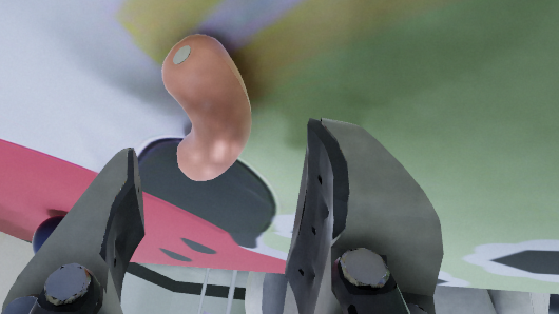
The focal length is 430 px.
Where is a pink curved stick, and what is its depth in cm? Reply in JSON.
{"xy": [207, 72], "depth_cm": 10.5}
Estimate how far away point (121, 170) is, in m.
0.108
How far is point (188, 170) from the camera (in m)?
0.151
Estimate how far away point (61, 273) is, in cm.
7.7
